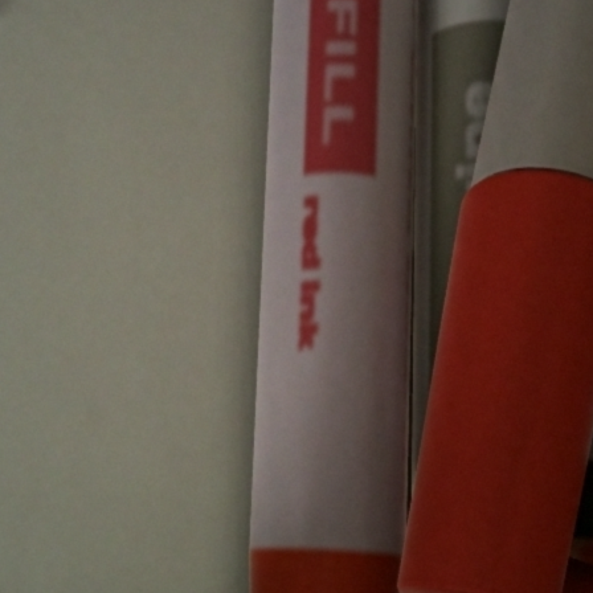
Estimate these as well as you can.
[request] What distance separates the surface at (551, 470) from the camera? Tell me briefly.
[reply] Approximately 0.098m.
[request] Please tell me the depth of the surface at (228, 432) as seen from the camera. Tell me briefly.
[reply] The depth is 0.128m.
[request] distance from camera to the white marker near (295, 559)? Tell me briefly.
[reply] Its depth is about 0.111m.
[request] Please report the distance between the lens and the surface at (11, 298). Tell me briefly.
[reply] I'd estimate 0.130m.
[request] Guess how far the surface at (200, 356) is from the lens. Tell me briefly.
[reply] Around 0.130m.
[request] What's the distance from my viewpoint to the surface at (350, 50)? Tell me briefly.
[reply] 0.124m or so.
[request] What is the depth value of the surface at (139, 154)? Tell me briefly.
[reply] It's roughly 0.136m from the lens.
